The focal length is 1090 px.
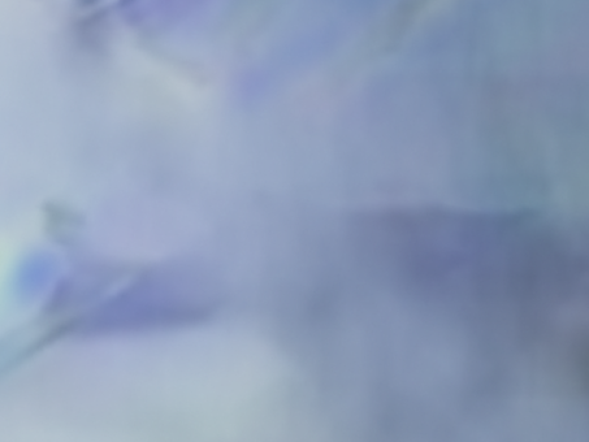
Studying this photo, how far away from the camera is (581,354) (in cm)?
10.8

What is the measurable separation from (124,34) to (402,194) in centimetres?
3.8

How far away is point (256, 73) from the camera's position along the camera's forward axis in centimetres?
12.5

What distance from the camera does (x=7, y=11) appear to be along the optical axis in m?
0.13

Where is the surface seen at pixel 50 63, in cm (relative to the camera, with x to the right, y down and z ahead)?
(-2.8, -1.8, 12.9)

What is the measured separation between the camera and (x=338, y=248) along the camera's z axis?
116 millimetres

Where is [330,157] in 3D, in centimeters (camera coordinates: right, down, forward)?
(0.4, -0.7, 12.0)

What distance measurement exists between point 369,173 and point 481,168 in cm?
1.2

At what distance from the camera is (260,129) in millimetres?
122

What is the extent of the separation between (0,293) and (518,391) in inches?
2.18

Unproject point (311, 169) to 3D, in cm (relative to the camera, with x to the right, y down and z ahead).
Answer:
(0.2, -0.6, 12.0)

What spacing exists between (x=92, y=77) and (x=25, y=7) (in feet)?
0.04

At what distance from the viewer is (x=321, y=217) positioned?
0.12m

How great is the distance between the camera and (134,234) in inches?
4.68

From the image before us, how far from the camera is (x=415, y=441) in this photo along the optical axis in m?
0.11

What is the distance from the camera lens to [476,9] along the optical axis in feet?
0.41
